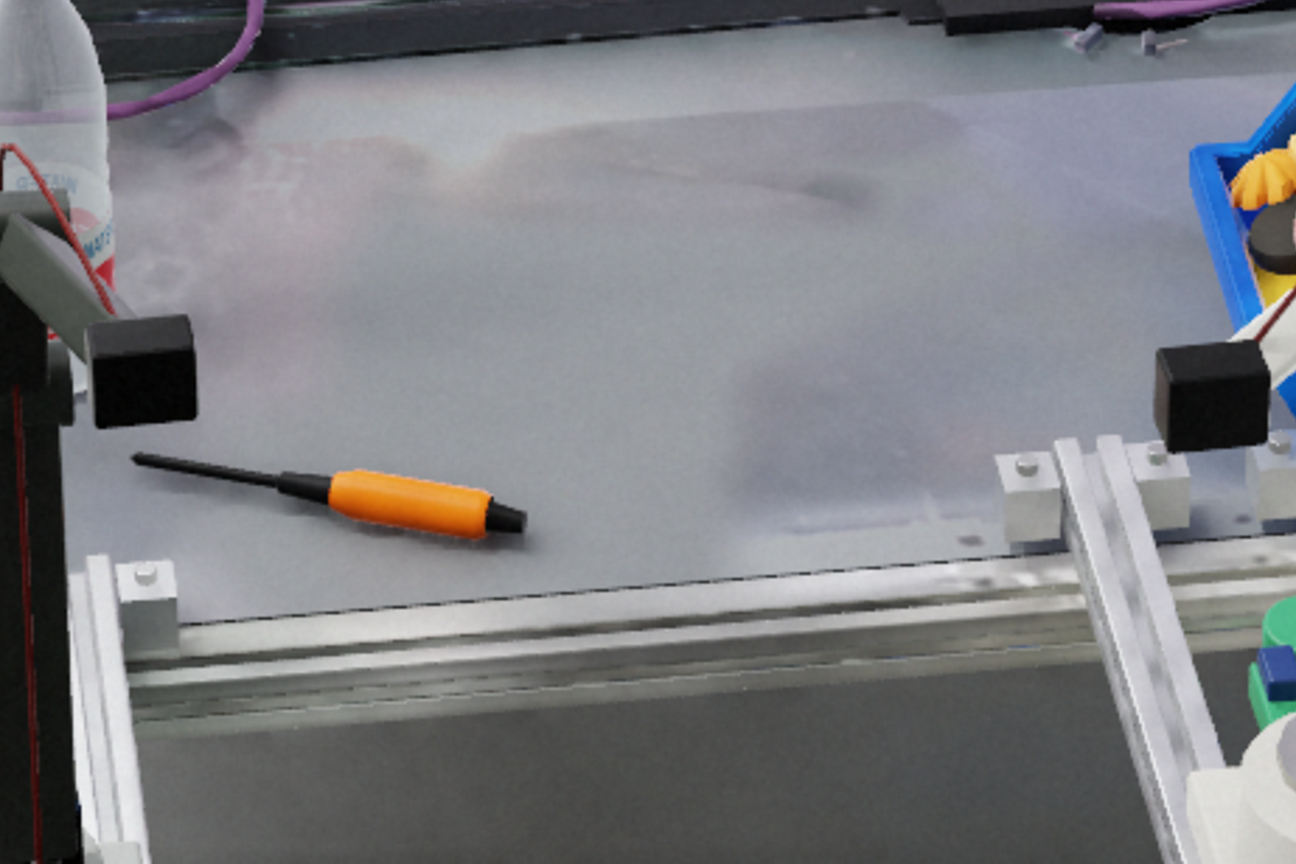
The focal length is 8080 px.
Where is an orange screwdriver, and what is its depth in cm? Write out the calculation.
Pixel: (377, 509)
Endpoints: (130, 457), (527, 523)
Size in the image = sqrt((527 - 130)^2 + (523 - 457)^2) = 402 px
Physical size: about 18.0 cm
Distance = focal length * physical size / size in the image = 8080 * 18.0 / 402 = 361.8 cm
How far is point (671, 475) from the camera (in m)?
3.544
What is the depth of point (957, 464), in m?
3.550
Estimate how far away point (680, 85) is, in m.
3.801
